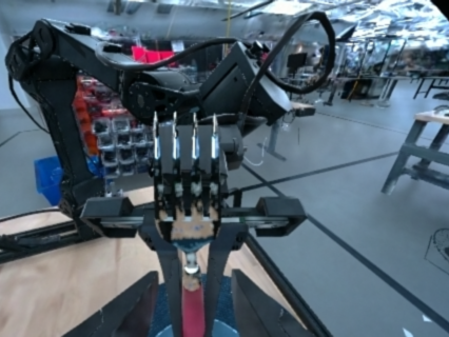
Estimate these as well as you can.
Q1. If the gripper were to line up with the surface at (235,264), would it shift left or right?
A1. right

Q2. If the gripper were to line up with the surface at (79,139), would it shift left or right?
A2. left

Q3. what move, relative to the hand itself, reaches the surface at (211,313)
A3. 1.0 cm to the right / 4.0 cm down / 2.5 cm forward

Q4. What is the up/down distance the TCP must travel in the tool frame to align with the surface at (79,139)?
A4. 8.9 cm up

Q5. Camera distance of the surface at (79,139)?
A5. 39.9 cm

Q6. how far ahead along the gripper direction is the surface at (235,264)
A6. 31.5 cm

